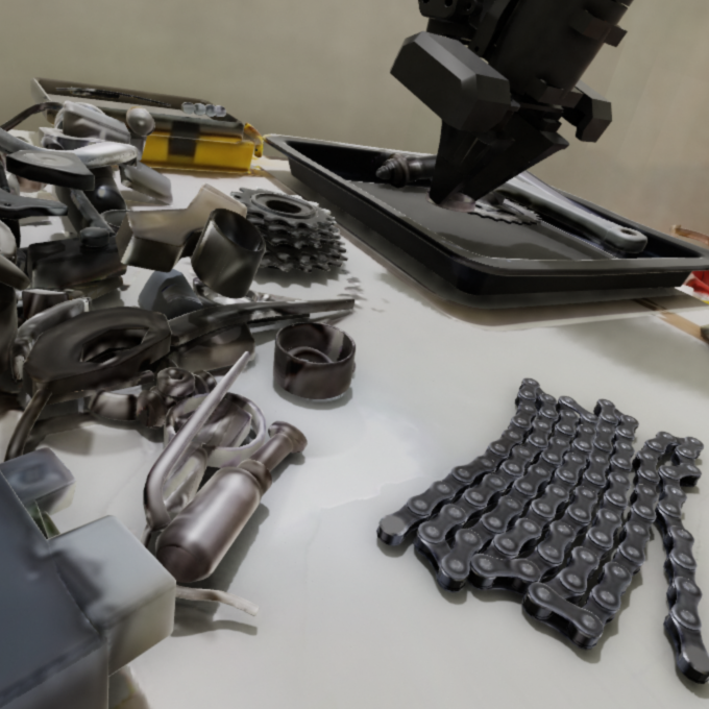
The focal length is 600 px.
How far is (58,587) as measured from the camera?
109 mm

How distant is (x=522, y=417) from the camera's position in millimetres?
246

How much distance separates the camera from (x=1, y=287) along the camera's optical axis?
0.20 meters

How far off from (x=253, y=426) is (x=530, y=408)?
117 millimetres

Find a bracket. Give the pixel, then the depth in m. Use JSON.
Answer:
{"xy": [237, 255], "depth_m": 0.230}

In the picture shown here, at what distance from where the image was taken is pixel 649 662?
163mm

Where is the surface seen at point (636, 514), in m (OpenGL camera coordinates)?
(0.097, -0.054, -0.207)

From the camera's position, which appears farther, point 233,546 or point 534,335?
point 534,335

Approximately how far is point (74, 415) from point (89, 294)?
0.08 meters

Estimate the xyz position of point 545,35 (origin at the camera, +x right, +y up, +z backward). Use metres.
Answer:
(0.109, 0.182, -0.331)

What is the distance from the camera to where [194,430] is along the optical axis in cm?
16.9

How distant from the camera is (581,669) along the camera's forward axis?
0.16m

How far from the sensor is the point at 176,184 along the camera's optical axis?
45.4 centimetres

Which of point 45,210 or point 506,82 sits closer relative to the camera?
point 45,210

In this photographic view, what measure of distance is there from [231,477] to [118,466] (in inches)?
1.67

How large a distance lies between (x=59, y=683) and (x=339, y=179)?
384 millimetres

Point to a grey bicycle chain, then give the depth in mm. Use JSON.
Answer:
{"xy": [587, 455], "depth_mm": 233}

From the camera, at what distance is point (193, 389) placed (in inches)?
7.96

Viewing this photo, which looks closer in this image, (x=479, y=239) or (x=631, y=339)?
(x=631, y=339)

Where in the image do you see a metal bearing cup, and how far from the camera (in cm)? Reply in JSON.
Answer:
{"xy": [314, 341], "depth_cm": 25.9}
